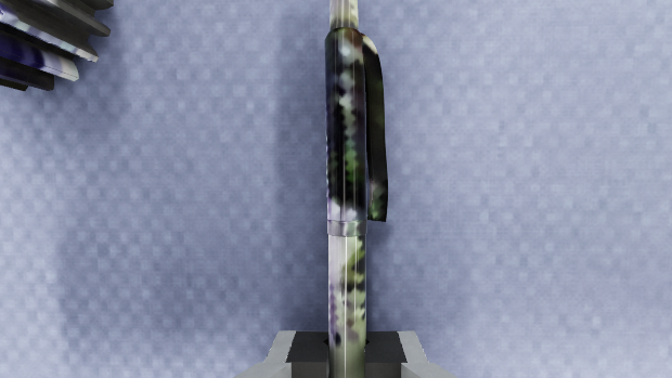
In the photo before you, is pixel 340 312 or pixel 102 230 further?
pixel 102 230

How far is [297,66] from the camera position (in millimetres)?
89

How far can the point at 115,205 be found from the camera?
94 mm

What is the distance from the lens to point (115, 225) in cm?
9.5

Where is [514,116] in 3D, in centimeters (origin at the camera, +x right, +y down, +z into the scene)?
(5.1, -2.1, 8.6)

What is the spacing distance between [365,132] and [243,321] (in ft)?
0.22

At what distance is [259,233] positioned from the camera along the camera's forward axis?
0.09 meters

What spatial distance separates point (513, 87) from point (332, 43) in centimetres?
5.3

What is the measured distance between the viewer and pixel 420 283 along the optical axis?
0.295 feet

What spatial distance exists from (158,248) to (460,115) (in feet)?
0.32

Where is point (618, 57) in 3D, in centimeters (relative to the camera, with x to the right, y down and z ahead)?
(7.9, -3.7, 8.4)

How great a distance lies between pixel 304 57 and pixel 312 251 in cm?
5.7

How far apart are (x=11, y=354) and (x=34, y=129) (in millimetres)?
73

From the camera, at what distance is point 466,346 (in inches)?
3.53

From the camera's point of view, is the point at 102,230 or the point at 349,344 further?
the point at 102,230

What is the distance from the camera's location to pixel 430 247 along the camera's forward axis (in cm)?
8.9

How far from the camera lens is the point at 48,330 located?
0.10m

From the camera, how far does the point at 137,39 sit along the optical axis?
9.2 cm

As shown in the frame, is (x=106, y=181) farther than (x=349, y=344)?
Yes

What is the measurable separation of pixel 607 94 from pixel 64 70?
6.04 inches

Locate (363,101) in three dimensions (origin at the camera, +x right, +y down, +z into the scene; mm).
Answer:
(7, -21, 75)
